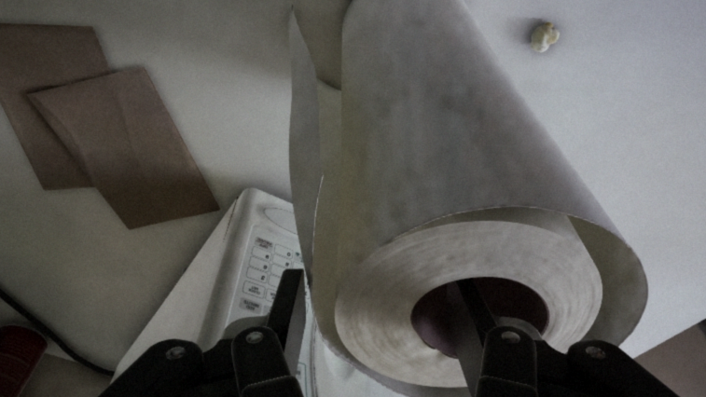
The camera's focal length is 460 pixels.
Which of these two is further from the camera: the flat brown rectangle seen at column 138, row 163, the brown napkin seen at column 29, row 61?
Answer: the flat brown rectangle
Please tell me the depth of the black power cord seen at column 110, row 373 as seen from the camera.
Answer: 661 millimetres
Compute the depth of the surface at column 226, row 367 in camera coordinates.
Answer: 115 millimetres
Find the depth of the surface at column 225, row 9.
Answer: 359 millimetres
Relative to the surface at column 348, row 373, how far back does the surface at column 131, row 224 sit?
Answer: 148 millimetres
